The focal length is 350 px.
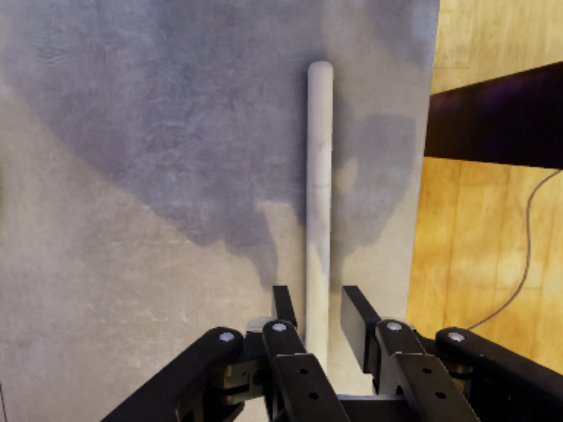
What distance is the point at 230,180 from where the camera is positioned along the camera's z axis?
168 mm

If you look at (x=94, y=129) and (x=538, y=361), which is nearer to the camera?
(x=94, y=129)

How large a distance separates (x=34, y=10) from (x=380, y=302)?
21.6cm

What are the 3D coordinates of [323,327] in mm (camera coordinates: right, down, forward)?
(21, 59, 179)

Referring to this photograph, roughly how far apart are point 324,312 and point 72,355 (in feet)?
0.452

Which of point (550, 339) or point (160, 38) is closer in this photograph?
point (160, 38)

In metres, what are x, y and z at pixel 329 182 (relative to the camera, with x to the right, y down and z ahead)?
(0.022, -0.013, 0.165)

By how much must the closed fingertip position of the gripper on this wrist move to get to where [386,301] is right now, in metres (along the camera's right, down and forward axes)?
(0.040, 0.003, 0.020)

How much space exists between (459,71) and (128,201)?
97.7 centimetres

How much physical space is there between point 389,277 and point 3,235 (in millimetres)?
198

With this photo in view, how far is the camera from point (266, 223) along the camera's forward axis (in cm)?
17.4

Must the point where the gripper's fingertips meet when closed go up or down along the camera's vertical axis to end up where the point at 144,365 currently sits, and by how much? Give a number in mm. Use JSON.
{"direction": "down", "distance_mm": 40}

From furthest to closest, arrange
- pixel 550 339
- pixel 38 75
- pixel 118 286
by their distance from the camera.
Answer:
pixel 550 339 → pixel 118 286 → pixel 38 75

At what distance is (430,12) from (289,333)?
15.1 centimetres

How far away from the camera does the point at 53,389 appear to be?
0.183m

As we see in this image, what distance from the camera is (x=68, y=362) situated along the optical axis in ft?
0.592

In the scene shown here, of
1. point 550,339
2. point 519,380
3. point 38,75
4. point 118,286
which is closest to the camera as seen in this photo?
point 519,380

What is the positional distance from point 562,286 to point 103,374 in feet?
4.169

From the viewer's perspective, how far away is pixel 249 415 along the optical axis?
0.196 meters

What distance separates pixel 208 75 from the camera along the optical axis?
15.7 cm

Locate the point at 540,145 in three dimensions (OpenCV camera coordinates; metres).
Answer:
(0.255, -0.065, 0.366)

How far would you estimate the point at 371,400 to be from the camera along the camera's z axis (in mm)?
92

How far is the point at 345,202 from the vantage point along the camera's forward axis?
176 millimetres

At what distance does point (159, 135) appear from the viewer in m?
0.160

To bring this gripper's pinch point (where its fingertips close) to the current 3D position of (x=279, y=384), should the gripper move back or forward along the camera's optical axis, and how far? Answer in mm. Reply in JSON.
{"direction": "back", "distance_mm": 76}

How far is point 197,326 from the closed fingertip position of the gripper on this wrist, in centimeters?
6.4
